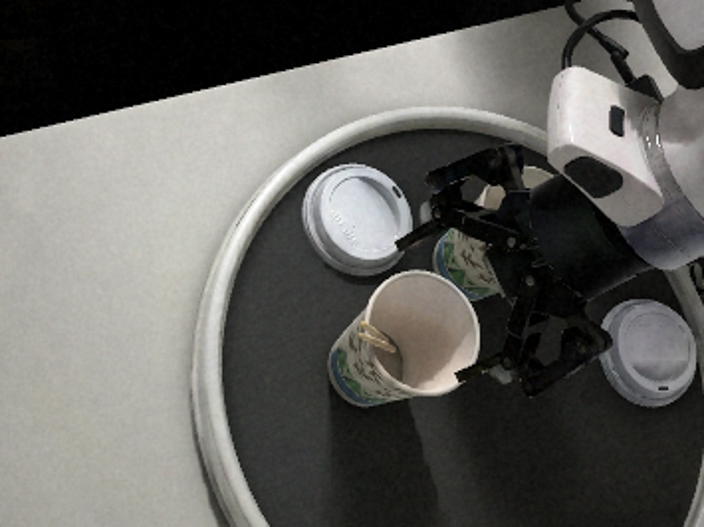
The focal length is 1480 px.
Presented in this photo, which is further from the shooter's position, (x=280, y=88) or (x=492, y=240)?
(x=280, y=88)

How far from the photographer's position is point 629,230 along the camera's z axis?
31.85 inches

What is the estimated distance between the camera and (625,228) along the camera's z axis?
0.809 meters

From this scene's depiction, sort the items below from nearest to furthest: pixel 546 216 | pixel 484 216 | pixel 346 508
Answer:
pixel 546 216 → pixel 484 216 → pixel 346 508

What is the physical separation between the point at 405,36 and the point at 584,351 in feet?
4.857

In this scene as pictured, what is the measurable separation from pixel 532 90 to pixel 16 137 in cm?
44.9

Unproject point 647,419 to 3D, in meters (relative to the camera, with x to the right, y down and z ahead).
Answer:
(0.244, 0.128, 1.214)

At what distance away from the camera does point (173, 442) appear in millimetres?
1080

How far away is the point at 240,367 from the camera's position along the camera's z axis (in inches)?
43.08

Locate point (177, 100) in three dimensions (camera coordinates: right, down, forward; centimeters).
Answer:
(-13.5, -12.7, 116.0)

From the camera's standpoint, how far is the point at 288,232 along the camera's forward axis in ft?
3.741

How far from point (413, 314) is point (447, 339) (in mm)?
35

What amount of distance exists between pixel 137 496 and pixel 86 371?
0.318ft

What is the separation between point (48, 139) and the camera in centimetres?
111.1

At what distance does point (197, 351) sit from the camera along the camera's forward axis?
3.591ft

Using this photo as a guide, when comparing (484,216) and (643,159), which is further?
(484,216)

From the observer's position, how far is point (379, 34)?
7.477 ft

